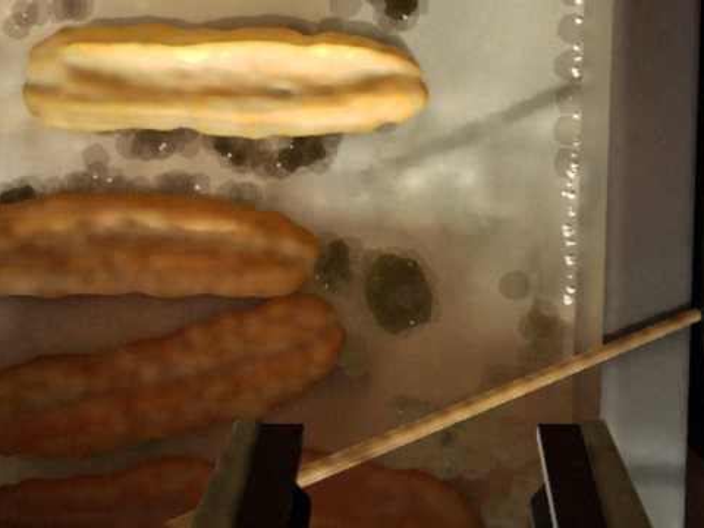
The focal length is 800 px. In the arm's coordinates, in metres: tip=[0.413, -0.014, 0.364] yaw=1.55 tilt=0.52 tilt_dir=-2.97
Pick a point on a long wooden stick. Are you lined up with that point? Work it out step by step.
Long wooden stick: at (446, 418)
Going straight down, the gripper lands at: (479, 316)
Offset right in the picture ≈ -0.010 m
Offset up in the picture ≈ -0.037 m
Picture right, in the arm's axes = (cos(yaw), sin(yaw)) = (cos(1.55), sin(1.55)) = (0.021, 1.000)
Picture up, in the arm's axes = (-sin(yaw), cos(yaw)) = (-1.000, 0.021)
Move = offset right · picture right + offset up · picture up = -0.010 · (0.021, 1.000) + (-0.037) · (-1.000, 0.021) = (0.037, -0.011) m
Target = tip + move = (0.413, -0.014) + (0.037, -0.011) = (0.450, -0.025) m
Distance to move = √(0.037² + (-0.011)²) = 0.039 m
Lined up (within 0.02 m)? 0.039 ≥ 0.02, so no
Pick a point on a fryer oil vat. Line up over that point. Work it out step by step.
Fryer oil vat: at (637, 52)
Going straight down, the gripper lands at: (479, 316)
Offset right in the picture ≈ 0.076 m
Offset up in the picture ≈ 0.133 m
Picture right, in the arm's axes = (cos(yaw), sin(yaw)) = (cos(1.55), sin(1.55)) = (0.021, 1.000)
Picture up, in the arm's axes = (-sin(yaw), cos(yaw)) = (-1.000, 0.021)
Move = offset right · picture right + offset up · picture up = 0.076 · (0.021, 1.000) + 0.133 · (-1.000, 0.021) = (-0.131, 0.079) m
Target = tip + move = (0.413, -0.014) + (-0.131, 0.079) = (0.282, 0.065) m
Distance to move = √((-0.131)² + 0.079²) = 0.153 m
Lined up before moving (within 0.02 m)? 0.153 ≥ 0.02, so no
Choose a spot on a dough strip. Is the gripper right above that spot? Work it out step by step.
Dough strip: at (104, 254)
Going straight down, the gripper lands at: (479, 316)
Offset right in the picture ≈ -0.248 m
Offset up in the picture ≈ 0.039 m
Picture right, in the arm's axes = (cos(yaw), sin(yaw)) = (cos(1.55), sin(1.55)) = (0.021, 1.000)
Picture up, in the arm's axes = (-sin(yaw), cos(yaw)) = (-1.000, 0.021)
Move = offset right · picture right + offset up · picture up = -0.248 · (0.021, 1.000) + 0.039 · (-1.000, 0.021) = (-0.044, -0.247) m
Target = tip + move = (0.413, -0.014) + (-0.044, -0.247) = (0.369, -0.261) m
Distance to move = √((-0.044)² + (-0.247)²) = 0.251 m
Lined up (within 0.02 m)? 0.251 ≥ 0.02, so no
